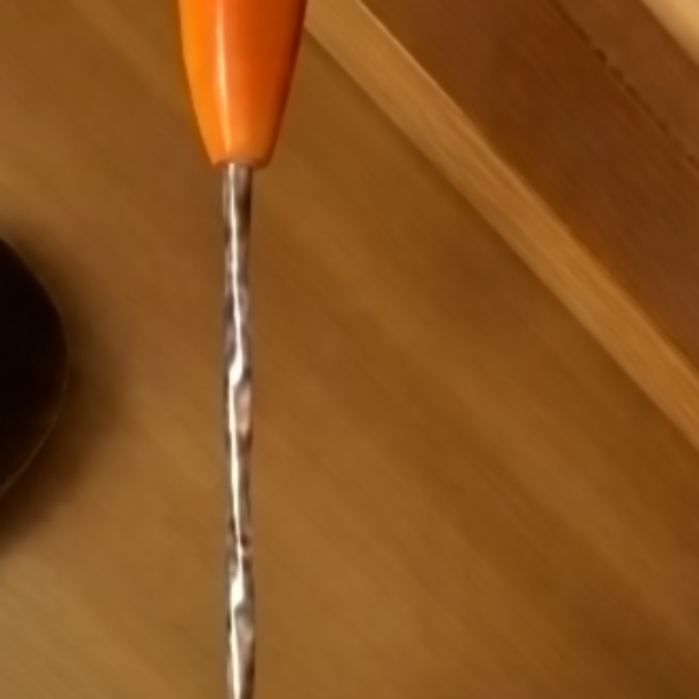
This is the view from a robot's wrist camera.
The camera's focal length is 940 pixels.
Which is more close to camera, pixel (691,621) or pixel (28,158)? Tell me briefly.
Looking at pixel (691,621) and pixel (28,158), the camera sits closer to pixel (28,158).
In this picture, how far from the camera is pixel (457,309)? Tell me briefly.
The depth of pixel (457,309) is 22.7 cm.
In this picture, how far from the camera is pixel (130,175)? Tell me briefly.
In camera coordinates, pixel (130,175) has a depth of 19.4 cm.
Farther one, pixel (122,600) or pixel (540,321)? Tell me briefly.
Between pixel (122,600) and pixel (540,321), the one lying at greater depth is pixel (540,321).
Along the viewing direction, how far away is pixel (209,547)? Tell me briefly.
Seen from the camera, pixel (209,547) lies at a depth of 18.6 cm.
